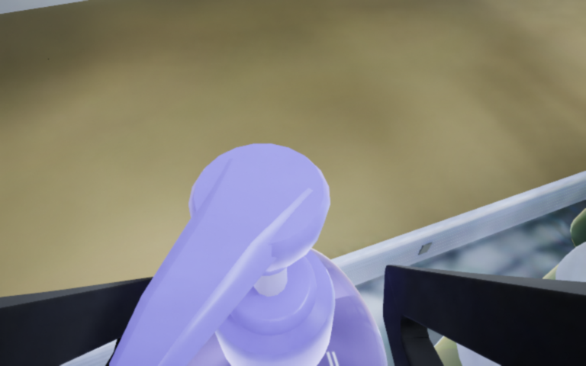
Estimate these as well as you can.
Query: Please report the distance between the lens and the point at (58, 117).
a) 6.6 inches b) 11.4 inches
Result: b
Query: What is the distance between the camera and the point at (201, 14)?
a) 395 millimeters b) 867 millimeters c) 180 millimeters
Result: a
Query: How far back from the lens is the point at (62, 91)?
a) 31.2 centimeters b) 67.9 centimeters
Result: a
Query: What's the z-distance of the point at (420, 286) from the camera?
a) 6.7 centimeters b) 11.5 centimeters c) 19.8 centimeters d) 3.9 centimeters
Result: a
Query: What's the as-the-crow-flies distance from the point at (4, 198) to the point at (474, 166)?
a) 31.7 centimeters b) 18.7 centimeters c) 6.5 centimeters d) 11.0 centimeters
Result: a
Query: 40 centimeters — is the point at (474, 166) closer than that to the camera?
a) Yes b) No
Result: a
